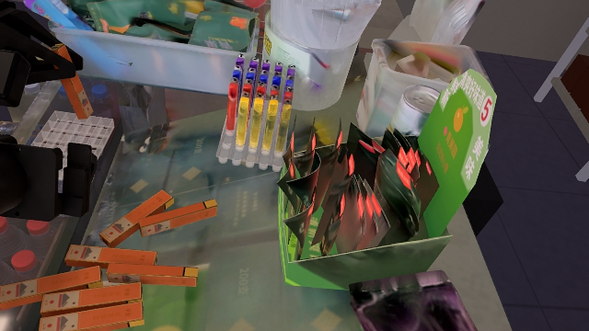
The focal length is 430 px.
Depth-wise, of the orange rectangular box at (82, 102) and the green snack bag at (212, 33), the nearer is the orange rectangular box.
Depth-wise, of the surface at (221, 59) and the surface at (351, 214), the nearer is the surface at (351, 214).
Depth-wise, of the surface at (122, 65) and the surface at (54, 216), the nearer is the surface at (54, 216).
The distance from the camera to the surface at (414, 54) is 23.0 inches.
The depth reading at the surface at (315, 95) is 24.1 inches.
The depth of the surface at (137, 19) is 21.3 inches.
